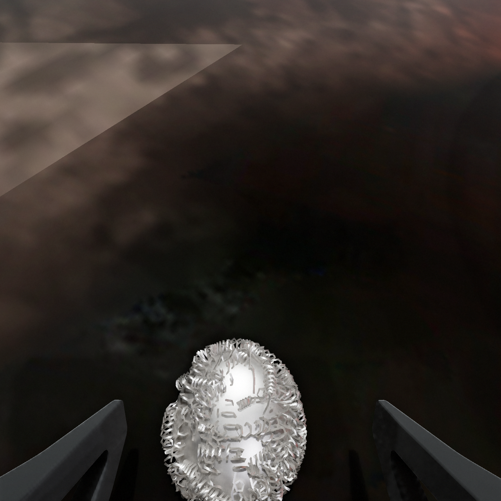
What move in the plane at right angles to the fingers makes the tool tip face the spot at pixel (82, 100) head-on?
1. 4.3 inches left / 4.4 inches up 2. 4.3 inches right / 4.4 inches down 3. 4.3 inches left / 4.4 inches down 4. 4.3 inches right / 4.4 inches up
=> 1. 4.3 inches left / 4.4 inches up
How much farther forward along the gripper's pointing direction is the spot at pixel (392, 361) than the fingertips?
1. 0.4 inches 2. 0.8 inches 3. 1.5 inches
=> 3. 1.5 inches
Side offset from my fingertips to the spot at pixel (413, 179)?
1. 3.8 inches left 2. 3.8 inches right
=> 2. 3.8 inches right
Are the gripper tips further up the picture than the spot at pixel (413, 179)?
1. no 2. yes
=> 1. no
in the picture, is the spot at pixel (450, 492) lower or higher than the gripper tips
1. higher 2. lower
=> 2. lower
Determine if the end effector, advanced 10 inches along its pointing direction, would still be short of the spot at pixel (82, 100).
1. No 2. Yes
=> 1. No
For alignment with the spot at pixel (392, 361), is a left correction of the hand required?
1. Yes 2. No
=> 2. No
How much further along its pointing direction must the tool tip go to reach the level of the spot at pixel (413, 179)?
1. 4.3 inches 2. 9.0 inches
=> 1. 4.3 inches
